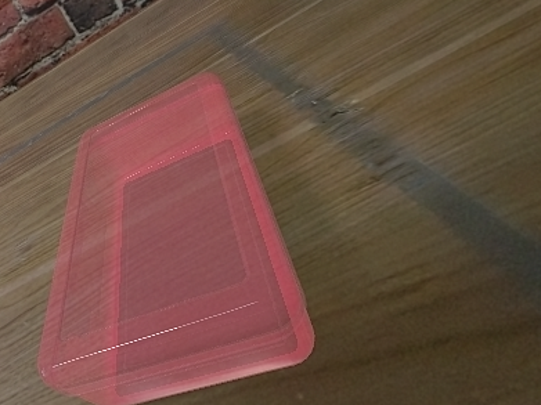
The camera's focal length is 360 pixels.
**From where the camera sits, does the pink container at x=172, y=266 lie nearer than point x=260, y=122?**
yes

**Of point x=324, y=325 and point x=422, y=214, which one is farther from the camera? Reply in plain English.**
For point x=422, y=214 versus point x=324, y=325, the deeper object is point x=422, y=214.

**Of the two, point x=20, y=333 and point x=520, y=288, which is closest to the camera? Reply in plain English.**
When point x=20, y=333 and point x=520, y=288 are compared by distance to the camera, the closer is point x=520, y=288.

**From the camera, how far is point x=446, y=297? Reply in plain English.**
The estimated depth of point x=446, y=297 from the camera is 180 mm.

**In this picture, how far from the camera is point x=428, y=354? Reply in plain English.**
Point x=428, y=354 appears at a camera distance of 165 mm.

